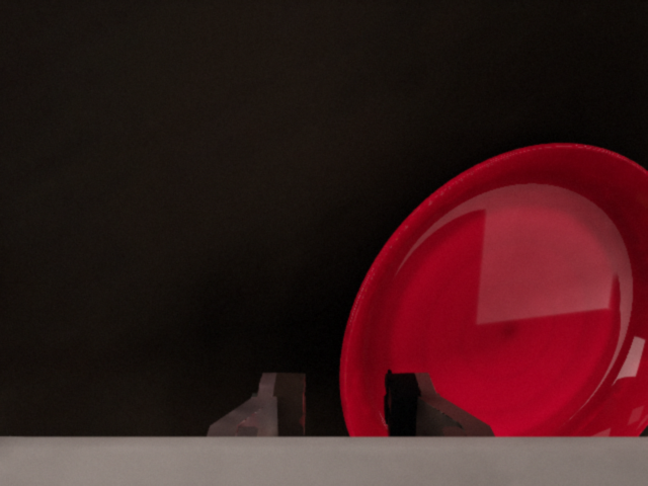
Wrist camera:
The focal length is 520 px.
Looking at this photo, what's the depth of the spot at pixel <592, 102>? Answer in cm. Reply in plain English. 23.9cm or so.
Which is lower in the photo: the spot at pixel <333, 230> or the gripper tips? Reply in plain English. In the photo, the gripper tips appear lower than the spot at pixel <333, 230>.
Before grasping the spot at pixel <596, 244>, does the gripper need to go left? no
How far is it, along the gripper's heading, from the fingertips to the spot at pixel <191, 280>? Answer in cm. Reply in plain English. 3.8cm forward.
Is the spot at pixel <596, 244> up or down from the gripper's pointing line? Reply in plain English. For pointing at the spot at pixel <596, 244>, the required vertical shift in the gripper's own frame is up.
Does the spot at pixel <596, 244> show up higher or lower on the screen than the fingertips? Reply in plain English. In the photo, the spot at pixel <596, 244> appears higher than the fingertips.
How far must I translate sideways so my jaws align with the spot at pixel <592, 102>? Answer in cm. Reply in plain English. About 11.6cm to the right.
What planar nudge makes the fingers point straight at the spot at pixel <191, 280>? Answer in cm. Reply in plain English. 6.1cm to the left and 2.7cm up should do it.
